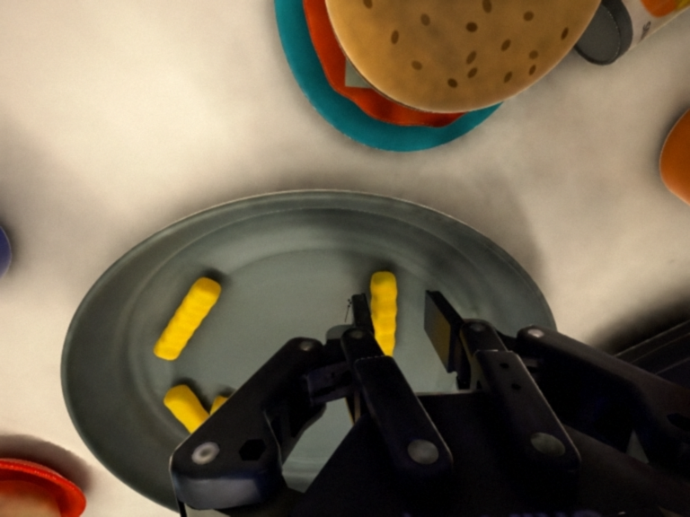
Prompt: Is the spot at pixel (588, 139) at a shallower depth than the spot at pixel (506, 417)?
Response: Nope.

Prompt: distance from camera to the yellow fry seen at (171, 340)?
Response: 17.5 cm.

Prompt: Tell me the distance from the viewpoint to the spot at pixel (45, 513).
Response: 23.0 cm.

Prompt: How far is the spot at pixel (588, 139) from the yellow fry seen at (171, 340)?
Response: 22.1 cm.

